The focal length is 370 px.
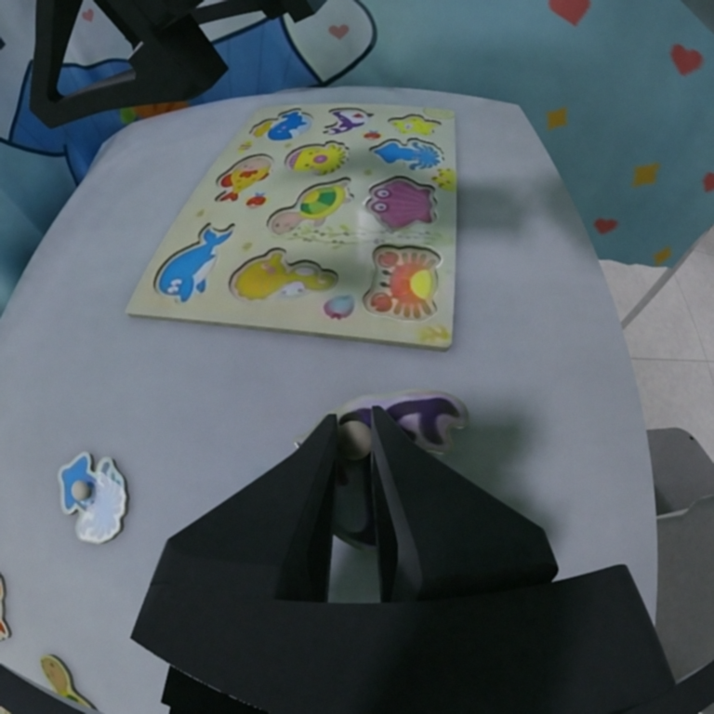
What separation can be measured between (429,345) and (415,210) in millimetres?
115

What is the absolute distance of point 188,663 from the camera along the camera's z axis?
30 mm

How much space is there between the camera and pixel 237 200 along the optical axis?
27.1 centimetres

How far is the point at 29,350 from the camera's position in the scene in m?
0.23

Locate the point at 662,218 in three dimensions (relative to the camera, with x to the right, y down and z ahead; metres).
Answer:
(0.555, -0.251, 0.475)

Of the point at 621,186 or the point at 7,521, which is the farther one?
the point at 621,186

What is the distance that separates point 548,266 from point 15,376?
432 mm

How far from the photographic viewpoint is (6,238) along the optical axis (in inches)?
10.30

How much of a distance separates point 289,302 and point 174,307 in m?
0.08

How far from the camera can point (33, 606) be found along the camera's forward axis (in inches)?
5.41

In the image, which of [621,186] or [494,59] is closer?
[494,59]

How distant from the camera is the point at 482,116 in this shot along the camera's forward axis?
1.093 feet

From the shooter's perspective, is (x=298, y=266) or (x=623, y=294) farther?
(x=623, y=294)

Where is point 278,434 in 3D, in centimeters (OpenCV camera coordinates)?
(-4.2, 4.1, 19.0)

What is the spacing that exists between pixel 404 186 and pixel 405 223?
4.5 cm

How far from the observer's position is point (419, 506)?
0.05 m

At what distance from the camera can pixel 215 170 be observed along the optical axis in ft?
0.97
